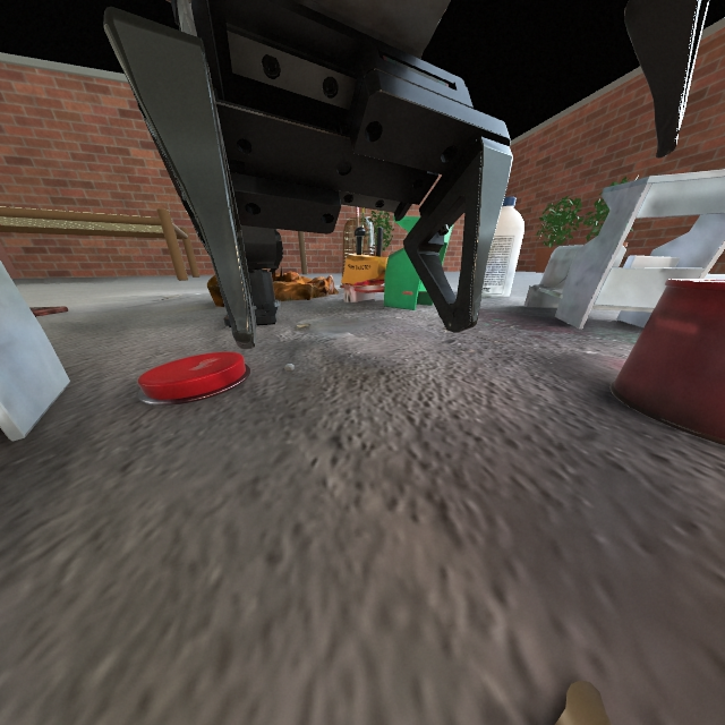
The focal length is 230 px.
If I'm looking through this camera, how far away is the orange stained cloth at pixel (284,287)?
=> 555 millimetres
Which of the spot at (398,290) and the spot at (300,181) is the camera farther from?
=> The spot at (398,290)
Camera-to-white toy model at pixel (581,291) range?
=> 302 millimetres
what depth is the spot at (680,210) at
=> 228 millimetres
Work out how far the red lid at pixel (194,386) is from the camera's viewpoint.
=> 143 millimetres
